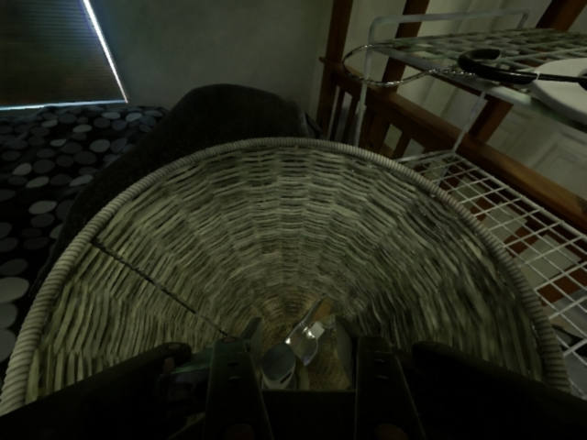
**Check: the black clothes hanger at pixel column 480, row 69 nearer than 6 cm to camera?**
No

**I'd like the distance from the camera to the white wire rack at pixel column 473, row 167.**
41.5 cm

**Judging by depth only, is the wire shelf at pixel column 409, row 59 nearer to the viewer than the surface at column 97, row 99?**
Yes

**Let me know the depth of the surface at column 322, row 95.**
109.0 cm

